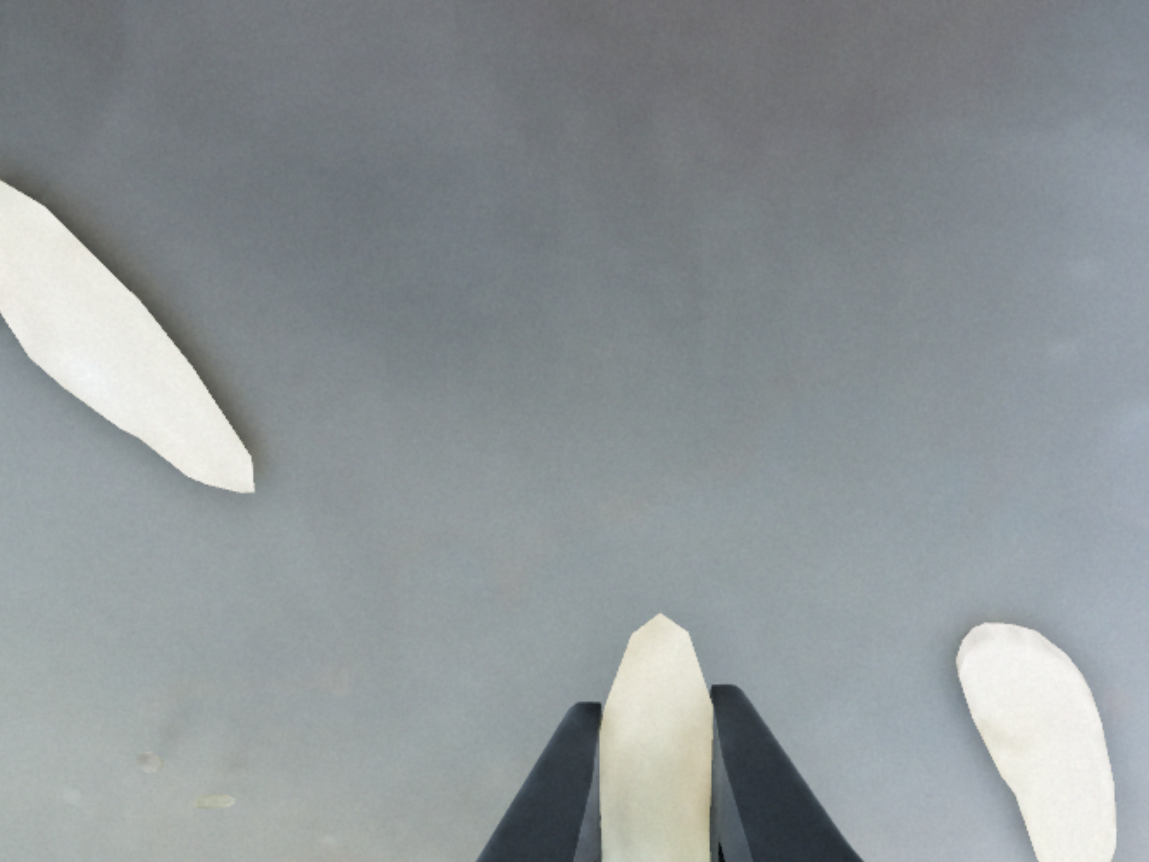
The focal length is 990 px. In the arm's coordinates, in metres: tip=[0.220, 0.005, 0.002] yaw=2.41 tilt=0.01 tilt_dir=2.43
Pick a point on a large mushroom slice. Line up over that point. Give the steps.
Large mushroom slice: pixel (1065, 823)
Where the gripper would land: (649, 467)
Offset right in the image: about 0.079 m
Offset up in the image: about -0.077 m
Image right, in the arm's axes = (cos(yaw), sin(yaw)) = (cos(2.41), sin(2.41)) = (-0.744, 0.668)
Image up, in the arm's axes = (-sin(yaw), cos(yaw)) = (-0.668, -0.744)
Move = offset right * image right + offset up * image up = 0.079 * (-0.744, 0.668) + (-0.077) * (-0.668, -0.744) = (-0.007, 0.110) m
New position = tip + move = (0.220, 0.005) + (-0.007, 0.110) = (0.213, 0.115) m
Length of the move = sqrt((-0.007)^2 + 0.110^2) = 0.110 m
Lined up already (within 0.02 m)? 0.110 >= 0.02, so no
